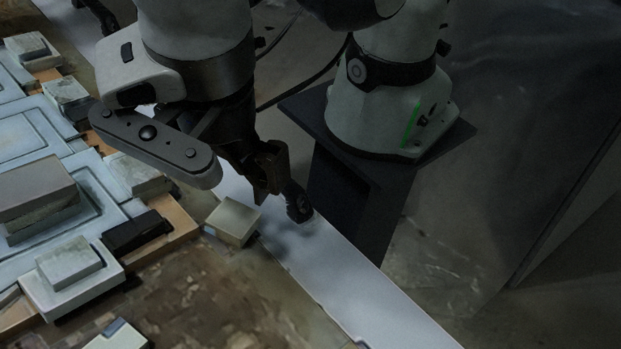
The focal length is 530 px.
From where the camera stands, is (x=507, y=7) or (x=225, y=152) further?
(x=507, y=7)

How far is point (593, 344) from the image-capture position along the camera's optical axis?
5.486 feet

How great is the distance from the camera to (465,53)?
1340 millimetres

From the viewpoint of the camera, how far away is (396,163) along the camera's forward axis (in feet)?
2.51

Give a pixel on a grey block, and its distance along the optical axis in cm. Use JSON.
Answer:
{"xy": [40, 183], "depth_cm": 55.9}

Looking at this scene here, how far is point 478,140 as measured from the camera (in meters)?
1.47

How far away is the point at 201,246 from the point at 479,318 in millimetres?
1300

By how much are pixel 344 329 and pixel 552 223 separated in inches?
45.90

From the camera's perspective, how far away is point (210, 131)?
467 millimetres

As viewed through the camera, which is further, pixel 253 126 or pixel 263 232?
pixel 263 232

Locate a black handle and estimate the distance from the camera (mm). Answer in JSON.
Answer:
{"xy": [299, 199], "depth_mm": 687}

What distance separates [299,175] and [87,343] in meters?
1.55

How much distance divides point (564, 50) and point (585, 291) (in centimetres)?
97.8

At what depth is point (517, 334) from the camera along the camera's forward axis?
166.2 cm

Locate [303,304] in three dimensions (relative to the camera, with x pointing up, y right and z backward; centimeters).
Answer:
(-14.5, -0.8, -59.1)

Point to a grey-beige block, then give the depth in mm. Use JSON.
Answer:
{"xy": [236, 217], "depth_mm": 644}

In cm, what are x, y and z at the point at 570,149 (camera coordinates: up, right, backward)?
(6.4, 67.1, -137.0)

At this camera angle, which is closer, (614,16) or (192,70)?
(192,70)

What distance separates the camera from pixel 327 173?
897mm

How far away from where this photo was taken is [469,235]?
69.21 inches
